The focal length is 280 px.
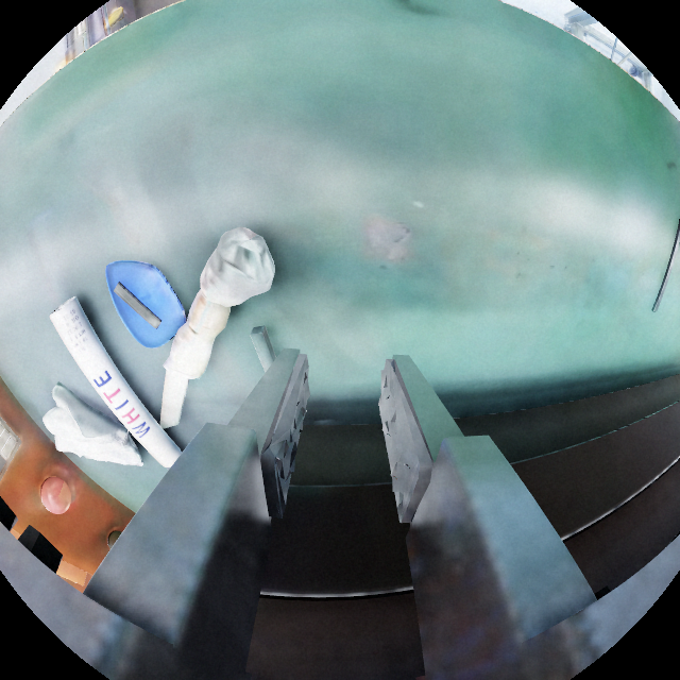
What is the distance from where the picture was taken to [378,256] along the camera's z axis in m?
0.089

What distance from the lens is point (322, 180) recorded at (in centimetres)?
7.5

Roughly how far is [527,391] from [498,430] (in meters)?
0.029

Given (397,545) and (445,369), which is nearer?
(397,545)

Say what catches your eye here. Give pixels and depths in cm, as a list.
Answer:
- crumpled white cloth (85, 422): 11.8 cm
- grey metal stick (656, 303): 10.0 cm
- small gray strip (149, 313): 9.2 cm
- white marker (87, 347): 8.9 cm
- blue plastic pick (171, 315): 9.5 cm

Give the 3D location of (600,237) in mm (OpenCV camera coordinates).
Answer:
(117, -46, 82)

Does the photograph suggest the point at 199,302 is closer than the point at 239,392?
Yes

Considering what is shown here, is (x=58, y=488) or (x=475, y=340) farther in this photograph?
(x=58, y=488)

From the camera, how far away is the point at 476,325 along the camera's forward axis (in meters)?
0.107

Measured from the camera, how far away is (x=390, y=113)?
63 millimetres

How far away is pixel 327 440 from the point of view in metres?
0.126

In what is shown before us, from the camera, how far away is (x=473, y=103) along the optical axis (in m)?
0.059

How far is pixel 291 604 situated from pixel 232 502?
0.262 feet

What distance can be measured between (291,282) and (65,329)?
0.333ft

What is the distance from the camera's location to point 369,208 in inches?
3.16

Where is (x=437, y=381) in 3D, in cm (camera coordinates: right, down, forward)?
(4.4, 1.9, 12.3)

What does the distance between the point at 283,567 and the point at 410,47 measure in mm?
161

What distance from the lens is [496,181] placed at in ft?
0.243
